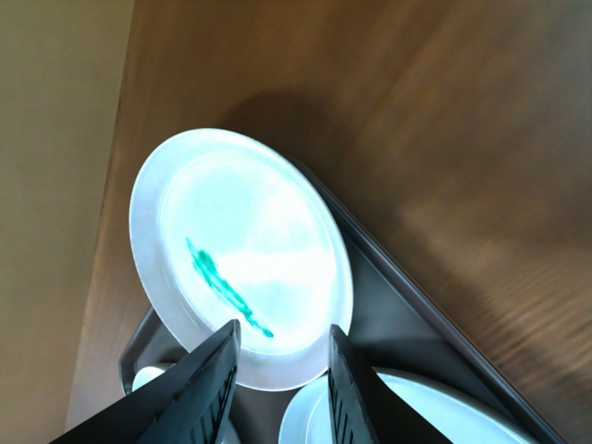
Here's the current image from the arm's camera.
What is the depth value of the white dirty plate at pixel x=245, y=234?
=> Approx. 0.171 metres.
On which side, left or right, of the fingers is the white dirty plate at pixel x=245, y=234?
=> Left.
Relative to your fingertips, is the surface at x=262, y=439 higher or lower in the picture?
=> Lower.
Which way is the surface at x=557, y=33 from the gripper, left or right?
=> Right.
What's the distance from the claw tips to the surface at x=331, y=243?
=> Approx. 0.063 metres.
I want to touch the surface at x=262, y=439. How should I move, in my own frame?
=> 0.028 metres left, then 0.183 metres down, then 0.062 metres forward.
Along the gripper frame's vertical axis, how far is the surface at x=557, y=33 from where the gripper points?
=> 0.108 metres up.
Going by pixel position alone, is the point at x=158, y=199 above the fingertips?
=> Yes.
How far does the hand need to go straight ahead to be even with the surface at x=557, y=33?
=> Approx. 0.042 metres.
